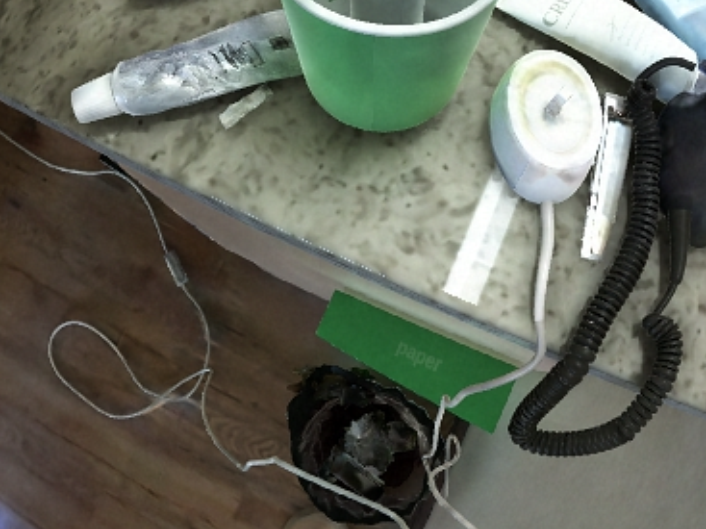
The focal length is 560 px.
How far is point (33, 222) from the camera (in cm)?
100.8
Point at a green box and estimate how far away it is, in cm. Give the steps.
Position in the image: (414, 347)
Edges: (402, 385), (426, 328)
Size in pixels = √((426 − 402)² + (385 − 328)²) = 62 px
True size ≈ 7.3 cm
Depth = focal length × true size ÷ size in pixels = 560 × 7.3 ÷ 62 = 65.9 cm
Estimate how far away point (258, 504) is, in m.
0.951
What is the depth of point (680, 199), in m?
0.227
